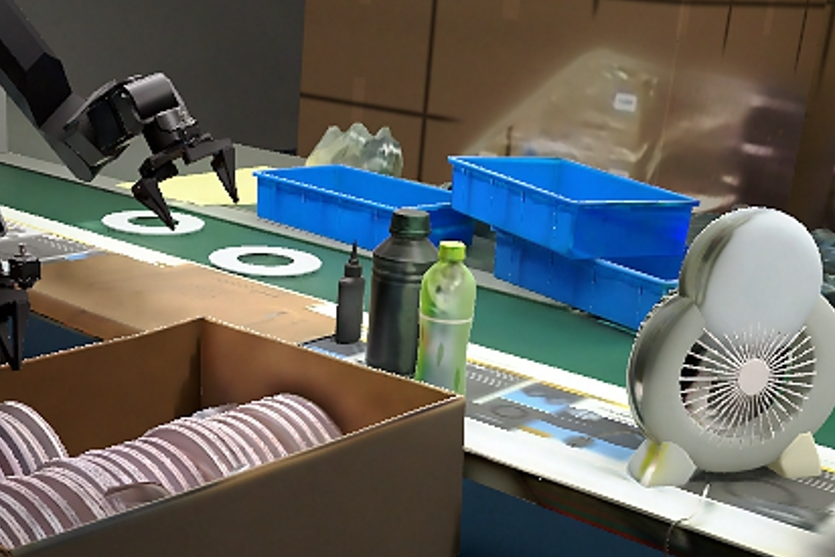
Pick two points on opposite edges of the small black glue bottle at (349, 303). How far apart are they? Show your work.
Physical size ~ 9.5 cm
Opposite edges: (347, 344), (352, 277)
Size in the image = sqrt((352 - 347)**2 + (344 - 277)**2) = 67 px
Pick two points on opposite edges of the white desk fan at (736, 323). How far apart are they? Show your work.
Physical size ~ 28.9 cm
Opposite edges: (736, 210), (736, 471)
Size in the image = 471 - 210 = 261 px
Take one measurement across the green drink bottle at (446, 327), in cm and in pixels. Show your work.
Physical size ~ 6.1 cm
Opposite edges: (419, 325), (469, 330)
Size in the image = sqrt((469 - 419)**2 + (330 - 325)**2) = 50 px
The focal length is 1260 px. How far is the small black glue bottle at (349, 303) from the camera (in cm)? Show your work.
Distance from the camera = focal length * physical size / size in the image = 1260 * 9.5 / 67 = 178.7 cm
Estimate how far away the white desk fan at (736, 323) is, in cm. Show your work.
Distance from the camera = focal length * physical size / size in the image = 1260 * 28.9 / 261 = 139.5 cm
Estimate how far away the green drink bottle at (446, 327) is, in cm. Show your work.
Distance from the camera = focal length * physical size / size in the image = 1260 * 6.1 / 50 = 153.7 cm
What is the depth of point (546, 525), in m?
3.11
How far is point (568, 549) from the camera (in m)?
2.99
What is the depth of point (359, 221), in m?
2.34
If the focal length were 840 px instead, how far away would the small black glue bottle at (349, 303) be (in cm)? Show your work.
Distance from the camera = focal length * physical size / size in the image = 840 * 9.5 / 67 = 119.1 cm
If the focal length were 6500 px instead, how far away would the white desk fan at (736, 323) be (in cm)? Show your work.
Distance from the camera = focal length * physical size / size in the image = 6500 * 28.9 / 261 = 719.7 cm
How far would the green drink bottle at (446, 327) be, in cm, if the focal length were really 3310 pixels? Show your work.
Distance from the camera = focal length * physical size / size in the image = 3310 * 6.1 / 50 = 403.8 cm
